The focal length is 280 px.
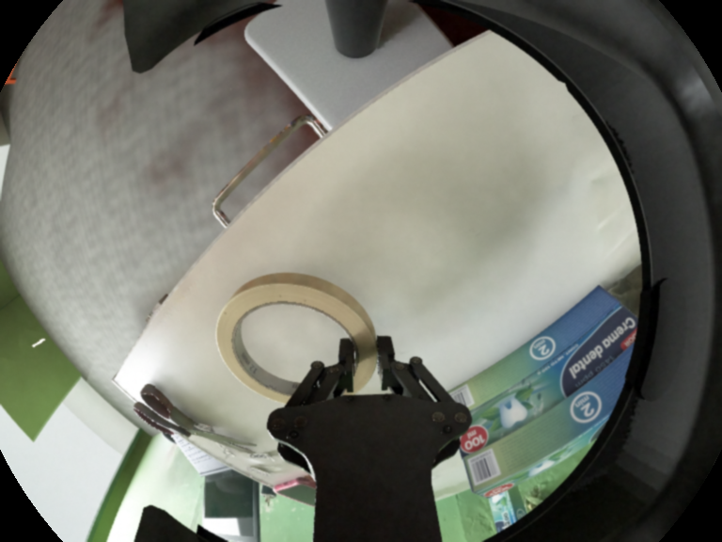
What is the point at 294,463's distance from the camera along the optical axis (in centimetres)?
10.5

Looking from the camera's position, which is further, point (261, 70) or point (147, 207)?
point (147, 207)

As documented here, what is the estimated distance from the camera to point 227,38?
75.0 centimetres

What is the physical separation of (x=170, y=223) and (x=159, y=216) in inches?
2.98

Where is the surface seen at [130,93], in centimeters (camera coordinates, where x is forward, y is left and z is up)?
(78.9, 108.6, 83.4)

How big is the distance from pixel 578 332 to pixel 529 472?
0.394 feet

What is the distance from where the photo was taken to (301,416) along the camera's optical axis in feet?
0.35

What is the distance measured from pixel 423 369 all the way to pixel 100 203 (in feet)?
5.70

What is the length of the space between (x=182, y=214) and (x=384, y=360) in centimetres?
126.7

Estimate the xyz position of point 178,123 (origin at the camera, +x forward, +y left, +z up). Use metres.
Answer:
(0.890, 0.782, 0.629)

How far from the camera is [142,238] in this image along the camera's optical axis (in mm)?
1099

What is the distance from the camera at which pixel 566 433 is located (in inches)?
5.10

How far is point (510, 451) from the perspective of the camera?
0.15 meters

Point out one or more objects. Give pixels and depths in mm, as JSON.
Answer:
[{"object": "blue green toothpaste box", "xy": [510, 411], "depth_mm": 179}, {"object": "cream masking tape roll", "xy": [279, 285], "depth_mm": 142}, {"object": "scissors", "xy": [177, 423], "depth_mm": 240}, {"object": "pink cased phone", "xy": [291, 488], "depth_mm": 320}]

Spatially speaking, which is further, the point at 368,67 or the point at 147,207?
the point at 147,207

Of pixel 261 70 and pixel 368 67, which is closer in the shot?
pixel 368 67

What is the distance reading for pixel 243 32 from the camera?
74.6cm

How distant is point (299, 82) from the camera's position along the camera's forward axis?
650 mm
